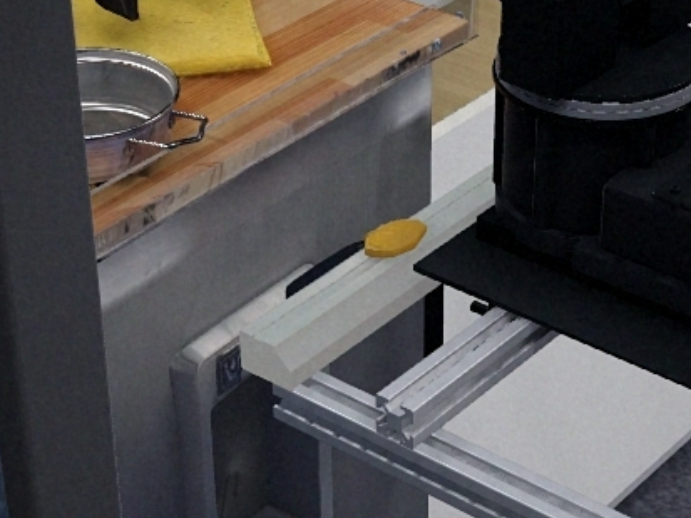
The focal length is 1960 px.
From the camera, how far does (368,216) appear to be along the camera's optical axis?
3.731ft

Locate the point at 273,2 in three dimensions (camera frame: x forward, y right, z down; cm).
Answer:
(113.9, -4.2, -15.0)

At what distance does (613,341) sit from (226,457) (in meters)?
0.380

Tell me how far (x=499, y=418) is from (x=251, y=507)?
0.295 m

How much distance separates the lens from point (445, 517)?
1.419 metres

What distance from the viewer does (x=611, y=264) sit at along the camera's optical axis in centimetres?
84.9

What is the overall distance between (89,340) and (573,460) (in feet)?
2.957

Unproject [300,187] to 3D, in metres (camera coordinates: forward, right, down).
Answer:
(1.074, -0.025, -0.039)

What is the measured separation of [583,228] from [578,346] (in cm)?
63.9

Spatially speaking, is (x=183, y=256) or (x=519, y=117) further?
(x=183, y=256)

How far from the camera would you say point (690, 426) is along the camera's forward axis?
1719mm

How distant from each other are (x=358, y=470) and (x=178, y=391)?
21.5cm

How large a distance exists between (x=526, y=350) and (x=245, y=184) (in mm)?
233

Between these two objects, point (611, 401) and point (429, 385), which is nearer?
point (429, 385)

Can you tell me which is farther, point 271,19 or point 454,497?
point 271,19

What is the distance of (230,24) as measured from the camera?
3.586 ft

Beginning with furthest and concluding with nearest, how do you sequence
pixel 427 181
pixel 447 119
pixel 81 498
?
pixel 447 119
pixel 427 181
pixel 81 498

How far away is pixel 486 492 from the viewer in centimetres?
79.2

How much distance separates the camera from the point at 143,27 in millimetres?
1091

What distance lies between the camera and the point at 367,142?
1110mm

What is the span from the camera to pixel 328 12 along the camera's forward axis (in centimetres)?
112.6

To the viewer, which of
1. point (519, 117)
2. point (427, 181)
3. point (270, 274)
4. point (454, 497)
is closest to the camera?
point (454, 497)

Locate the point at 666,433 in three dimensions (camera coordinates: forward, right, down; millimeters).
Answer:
(1683, 276, 150)
